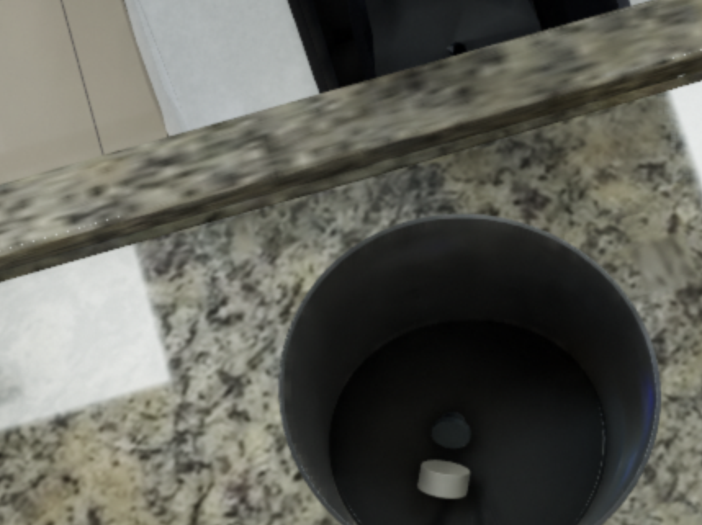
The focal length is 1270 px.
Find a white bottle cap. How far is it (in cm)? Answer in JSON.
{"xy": [447, 484], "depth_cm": 58.4}
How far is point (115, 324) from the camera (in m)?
0.62
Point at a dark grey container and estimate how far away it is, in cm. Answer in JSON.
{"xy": [498, 354], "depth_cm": 62.0}
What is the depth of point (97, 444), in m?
0.61
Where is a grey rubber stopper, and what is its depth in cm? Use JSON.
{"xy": [449, 424], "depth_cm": 59.7}
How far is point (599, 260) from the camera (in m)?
0.63
